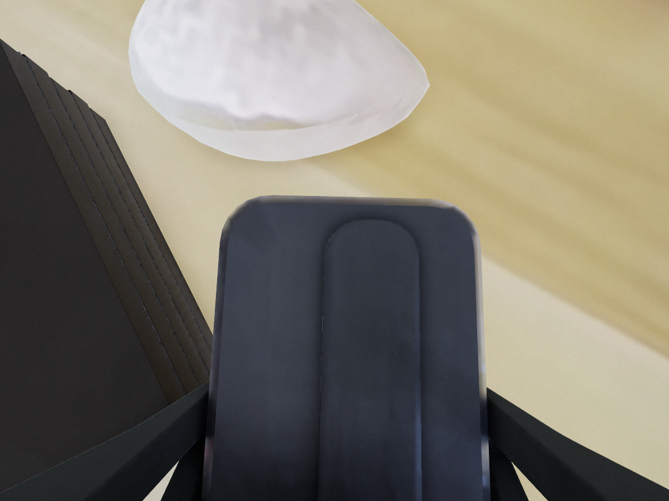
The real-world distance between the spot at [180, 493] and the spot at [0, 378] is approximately 0.09 m.
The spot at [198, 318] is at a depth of 0.19 m.
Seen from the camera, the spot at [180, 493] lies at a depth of 0.09 m.
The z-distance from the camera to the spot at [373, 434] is 0.08 m.
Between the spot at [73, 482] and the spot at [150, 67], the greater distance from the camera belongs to the spot at [150, 67].
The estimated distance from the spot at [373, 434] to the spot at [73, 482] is 0.06 m.
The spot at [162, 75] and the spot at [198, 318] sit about 0.11 m from each other.
